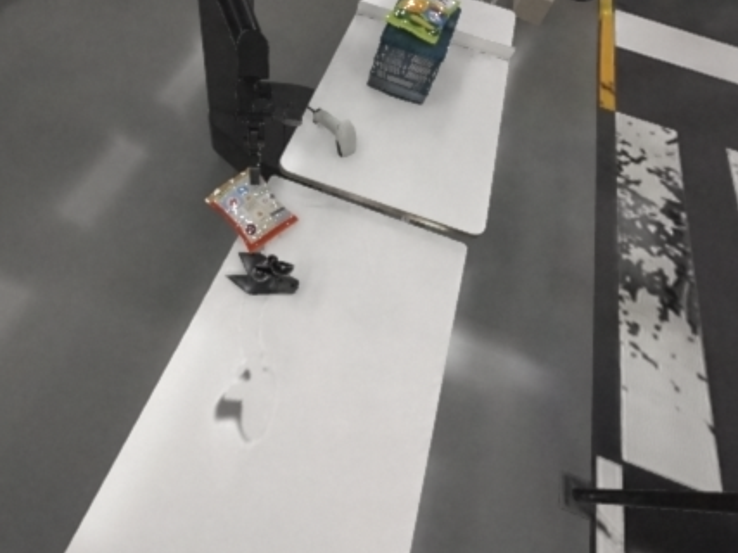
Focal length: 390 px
From the camera's viewpoint, the closer of the black scanner stand at 279,273 and the dark teal crate at 388,37 is the black scanner stand.
From the camera's viewpoint, the closer of the white divider strip at 467,40 and the green snack bag at 427,23 is the green snack bag.
From the camera's viewpoint, the closer of the white barcode scanner at 346,142 and the surface at 519,540 is the white barcode scanner at 346,142.
From the camera's viewpoint, the closer of the surface at 528,266 and the surface at 30,216 is the surface at 30,216.
From the camera's viewpoint, the closer of the surface at 557,441 and the surface at 320,211 is the surface at 320,211.
From where the picture was taken, the surface at 2,118 is about 1.7 m away.
The camera sees the surface at 152,125 at a depth of 1.9 m.
